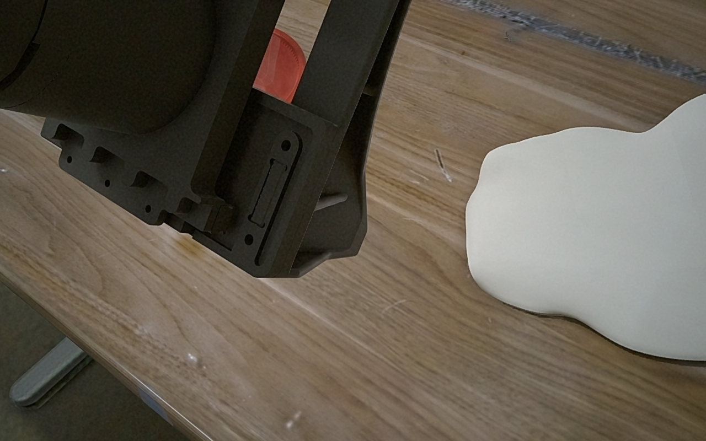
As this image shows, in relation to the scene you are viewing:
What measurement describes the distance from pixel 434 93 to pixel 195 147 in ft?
1.625

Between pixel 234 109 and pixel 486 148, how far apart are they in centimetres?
44.1

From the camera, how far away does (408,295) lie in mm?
567

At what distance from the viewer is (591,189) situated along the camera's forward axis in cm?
57.5

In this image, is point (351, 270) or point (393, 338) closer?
point (393, 338)

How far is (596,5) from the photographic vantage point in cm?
77.6

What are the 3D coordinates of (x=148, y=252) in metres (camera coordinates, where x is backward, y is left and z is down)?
(-0.621, 0.151, 0.023)

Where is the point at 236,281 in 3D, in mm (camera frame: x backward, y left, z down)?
(-592, 82, 43)

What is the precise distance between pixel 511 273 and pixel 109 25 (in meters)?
0.389

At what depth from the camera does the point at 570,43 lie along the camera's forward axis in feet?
2.430

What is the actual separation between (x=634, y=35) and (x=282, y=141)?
57.9 cm

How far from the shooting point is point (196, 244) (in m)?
0.621

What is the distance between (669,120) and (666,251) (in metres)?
0.119

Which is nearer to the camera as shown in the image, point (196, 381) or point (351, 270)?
point (196, 381)

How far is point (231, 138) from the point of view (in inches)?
9.62

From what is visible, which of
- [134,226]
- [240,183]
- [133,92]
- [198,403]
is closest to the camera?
[133,92]

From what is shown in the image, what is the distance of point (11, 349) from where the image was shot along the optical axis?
1.681 metres

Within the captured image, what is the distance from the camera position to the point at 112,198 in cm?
26.3

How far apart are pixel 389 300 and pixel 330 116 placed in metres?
0.335

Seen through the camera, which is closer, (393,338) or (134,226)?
(393,338)

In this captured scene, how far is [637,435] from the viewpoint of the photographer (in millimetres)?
480

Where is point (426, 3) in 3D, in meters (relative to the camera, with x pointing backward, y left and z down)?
(-0.808, -0.071, -0.208)

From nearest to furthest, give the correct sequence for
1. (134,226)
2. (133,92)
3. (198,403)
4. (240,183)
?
(133,92) → (240,183) → (198,403) → (134,226)
